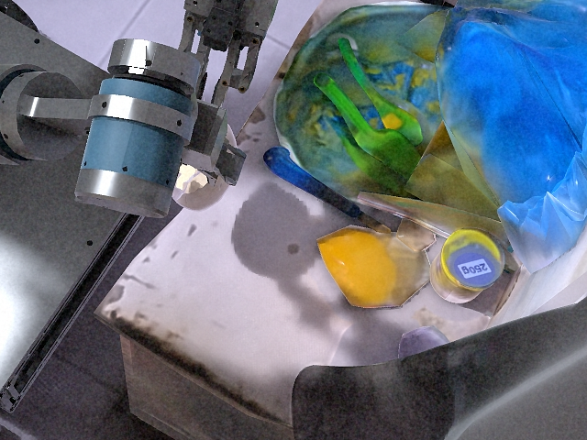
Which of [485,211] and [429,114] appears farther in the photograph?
[429,114]

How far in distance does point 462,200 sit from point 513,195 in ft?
0.281

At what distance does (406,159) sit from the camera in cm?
130.7

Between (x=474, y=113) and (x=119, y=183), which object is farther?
(x=474, y=113)

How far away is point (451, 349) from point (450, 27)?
416 mm

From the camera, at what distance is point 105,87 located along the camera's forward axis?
2.105ft

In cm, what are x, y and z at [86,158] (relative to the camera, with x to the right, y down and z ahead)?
(-12.8, -3.8, 63.8)

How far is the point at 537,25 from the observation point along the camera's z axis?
1.153 metres

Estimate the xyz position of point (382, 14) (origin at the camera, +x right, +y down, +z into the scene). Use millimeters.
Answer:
(123, -283, 1404)

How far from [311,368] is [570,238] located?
0.358m

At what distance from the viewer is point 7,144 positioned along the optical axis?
2.316 ft

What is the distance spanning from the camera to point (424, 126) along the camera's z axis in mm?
1358

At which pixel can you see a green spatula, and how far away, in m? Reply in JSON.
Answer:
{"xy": [379, 140], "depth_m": 1.314}

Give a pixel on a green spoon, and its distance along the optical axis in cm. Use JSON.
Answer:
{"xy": [412, 127], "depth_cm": 134.4}

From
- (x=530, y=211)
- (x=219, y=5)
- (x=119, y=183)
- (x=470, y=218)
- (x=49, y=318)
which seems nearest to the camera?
(x=119, y=183)

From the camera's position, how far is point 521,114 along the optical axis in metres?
1.138

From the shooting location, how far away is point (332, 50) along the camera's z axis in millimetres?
1376

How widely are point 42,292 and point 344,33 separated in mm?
637

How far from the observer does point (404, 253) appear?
127.9 cm
